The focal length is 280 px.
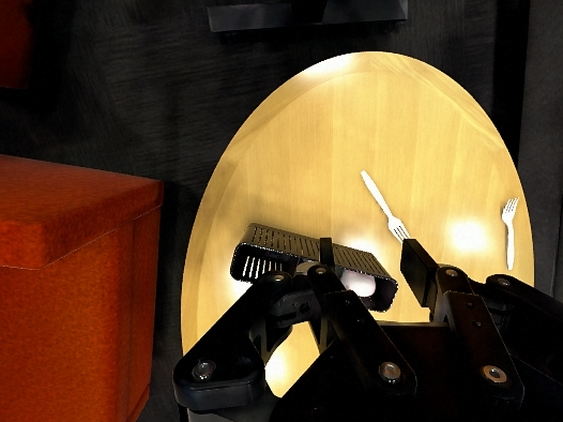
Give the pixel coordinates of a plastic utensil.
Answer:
(510,260)

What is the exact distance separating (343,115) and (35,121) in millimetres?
1086

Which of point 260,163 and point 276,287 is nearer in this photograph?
point 276,287

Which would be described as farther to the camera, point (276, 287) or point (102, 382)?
point (102, 382)

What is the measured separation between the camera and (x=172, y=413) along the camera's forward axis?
4.401ft

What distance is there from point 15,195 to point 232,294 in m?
0.427

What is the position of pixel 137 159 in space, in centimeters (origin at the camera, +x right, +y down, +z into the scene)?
(-49.8, -18.7, 104.0)

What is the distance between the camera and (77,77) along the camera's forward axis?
97.6cm

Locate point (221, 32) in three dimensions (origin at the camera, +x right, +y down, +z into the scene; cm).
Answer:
(-17.2, -54.2, 85.3)

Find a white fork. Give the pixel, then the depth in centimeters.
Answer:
[379, 198], 48.8 centimeters

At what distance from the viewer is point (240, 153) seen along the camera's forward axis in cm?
48.3

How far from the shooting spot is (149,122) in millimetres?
1005

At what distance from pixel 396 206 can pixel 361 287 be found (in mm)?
170

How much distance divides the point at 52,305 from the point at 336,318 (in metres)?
0.839

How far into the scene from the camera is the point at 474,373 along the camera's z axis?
64mm

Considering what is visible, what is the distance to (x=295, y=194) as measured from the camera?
0.499m

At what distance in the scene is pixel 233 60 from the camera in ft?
3.092

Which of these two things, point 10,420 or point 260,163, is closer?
point 260,163

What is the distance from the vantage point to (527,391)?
65mm
